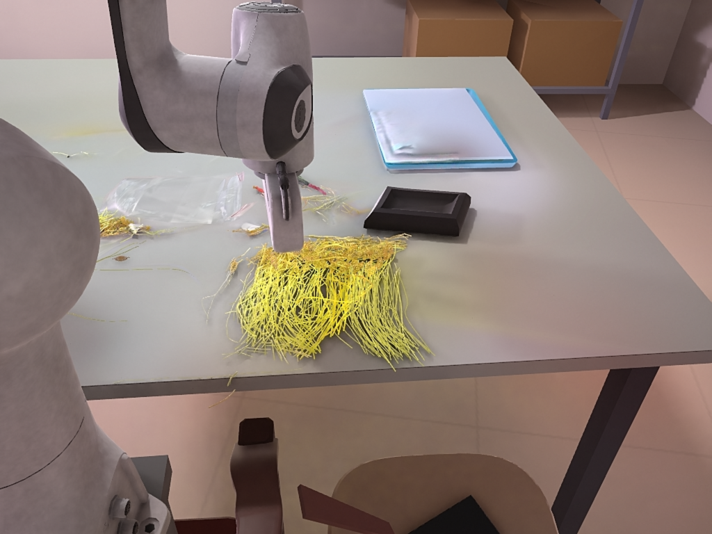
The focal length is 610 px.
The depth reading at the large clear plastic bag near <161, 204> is nine hundred three millimetres.
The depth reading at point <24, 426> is three hundred seventy-six millimetres.
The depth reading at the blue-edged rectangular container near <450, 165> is one thousand fifty-two millimetres.
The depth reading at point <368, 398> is one thousand five hundred eighty-eight millimetres.
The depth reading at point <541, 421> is one thousand five hundred forty-six millimetres.
